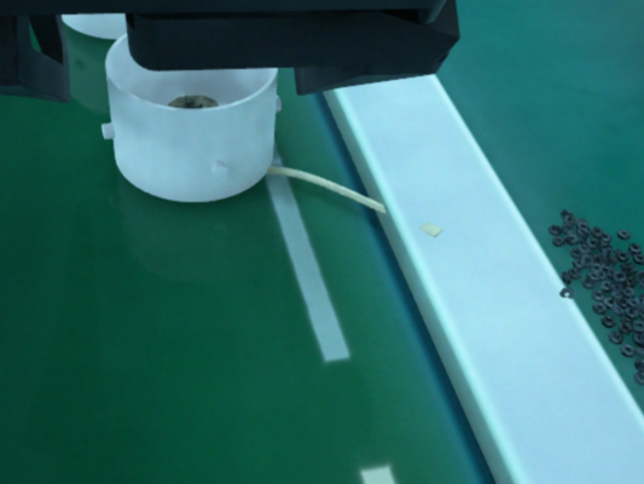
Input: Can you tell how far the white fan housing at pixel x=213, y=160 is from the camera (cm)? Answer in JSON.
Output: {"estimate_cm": 25.1}
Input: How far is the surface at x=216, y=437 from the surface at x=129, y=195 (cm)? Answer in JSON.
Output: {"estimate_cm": 8.9}
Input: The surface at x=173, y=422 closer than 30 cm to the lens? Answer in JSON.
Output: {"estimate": true}
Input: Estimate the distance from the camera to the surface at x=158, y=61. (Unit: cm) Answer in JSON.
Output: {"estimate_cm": 18.1}
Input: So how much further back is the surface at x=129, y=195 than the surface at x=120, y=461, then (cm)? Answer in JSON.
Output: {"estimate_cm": 6.5}
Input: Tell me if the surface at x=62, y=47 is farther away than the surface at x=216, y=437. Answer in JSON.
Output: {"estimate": true}
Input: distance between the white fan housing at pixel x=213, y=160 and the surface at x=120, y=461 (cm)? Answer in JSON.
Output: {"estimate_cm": 9.2}
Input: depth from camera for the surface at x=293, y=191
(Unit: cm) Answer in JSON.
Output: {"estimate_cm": 26.9}
